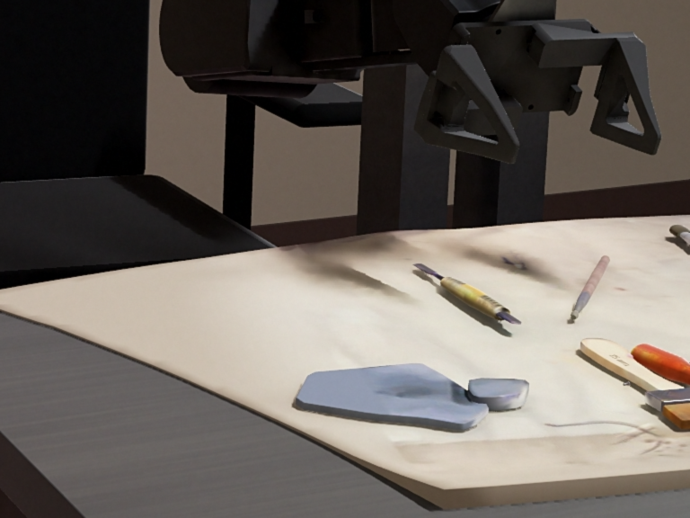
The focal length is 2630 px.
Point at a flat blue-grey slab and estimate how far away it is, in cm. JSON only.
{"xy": [437, 402], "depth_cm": 138.6}
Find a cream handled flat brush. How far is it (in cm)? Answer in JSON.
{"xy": [597, 350], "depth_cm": 149.1}
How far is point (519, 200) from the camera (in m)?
2.223
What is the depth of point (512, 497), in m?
1.256
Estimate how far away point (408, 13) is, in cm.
170.8
